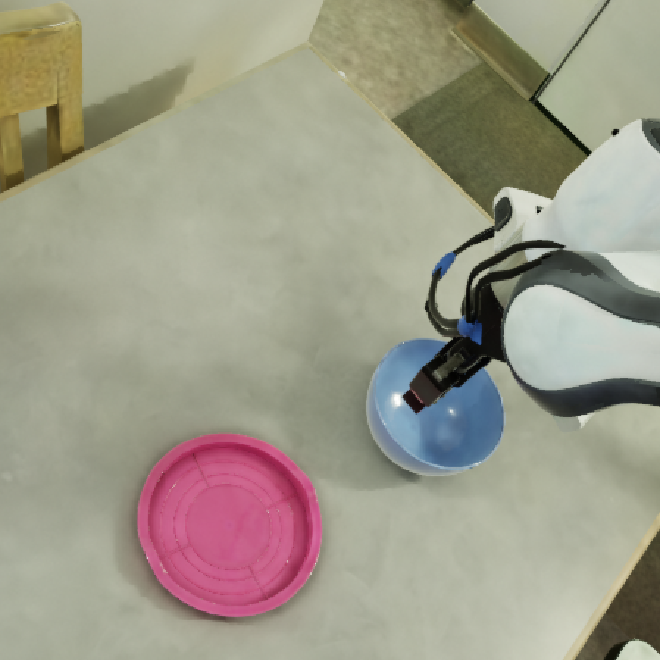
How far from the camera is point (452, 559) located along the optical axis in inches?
34.80

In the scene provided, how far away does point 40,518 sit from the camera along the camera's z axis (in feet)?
2.507

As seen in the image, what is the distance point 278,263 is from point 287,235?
4.3 centimetres

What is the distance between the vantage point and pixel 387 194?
3.633 feet

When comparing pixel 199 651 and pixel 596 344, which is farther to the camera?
pixel 199 651

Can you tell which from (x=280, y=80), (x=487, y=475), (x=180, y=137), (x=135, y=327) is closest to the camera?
(x=135, y=327)

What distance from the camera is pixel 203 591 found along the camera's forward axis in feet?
2.556

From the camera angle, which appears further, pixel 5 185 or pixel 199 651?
pixel 5 185

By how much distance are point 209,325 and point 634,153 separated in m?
0.500

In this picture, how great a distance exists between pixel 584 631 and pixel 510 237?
0.464 m

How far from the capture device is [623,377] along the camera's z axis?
0.480 m

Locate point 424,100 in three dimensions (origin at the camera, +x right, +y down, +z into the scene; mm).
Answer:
(259, -632, 2402)

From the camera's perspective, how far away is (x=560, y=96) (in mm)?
2493

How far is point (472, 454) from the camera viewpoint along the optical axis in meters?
0.911

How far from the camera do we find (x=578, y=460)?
100.3 centimetres

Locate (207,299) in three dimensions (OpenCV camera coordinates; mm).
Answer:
(-132, -33, 937)

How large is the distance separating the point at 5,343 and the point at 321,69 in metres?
0.586

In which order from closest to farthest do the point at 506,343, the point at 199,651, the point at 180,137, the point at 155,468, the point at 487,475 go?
the point at 506,343 < the point at 199,651 < the point at 155,468 < the point at 487,475 < the point at 180,137

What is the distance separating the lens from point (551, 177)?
2.431m

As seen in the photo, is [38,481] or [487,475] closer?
[38,481]

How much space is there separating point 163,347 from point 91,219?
16.8cm

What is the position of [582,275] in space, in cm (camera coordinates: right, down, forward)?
(14.5, -3.1, 49.9)

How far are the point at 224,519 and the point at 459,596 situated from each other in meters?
0.251
